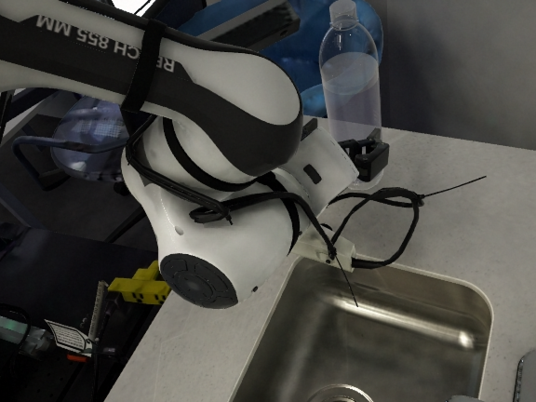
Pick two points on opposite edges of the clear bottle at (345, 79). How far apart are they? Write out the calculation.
Physical size ≈ 7.1 cm
Edge pixels: (322, 81), (379, 78)
Apparent size = √((379 - 322)² + (81 - 78)²) = 57 px
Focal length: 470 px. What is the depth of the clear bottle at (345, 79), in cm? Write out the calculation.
Depth = focal length · physical size / apparent size = 470 · 7.1 / 57 = 58.5 cm
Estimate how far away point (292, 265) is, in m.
0.66
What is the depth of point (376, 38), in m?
1.02
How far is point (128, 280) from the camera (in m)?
0.80
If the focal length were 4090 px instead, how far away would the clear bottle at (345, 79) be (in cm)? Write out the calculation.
Depth = focal length · physical size / apparent size = 4090 · 7.1 / 57 = 509.5 cm
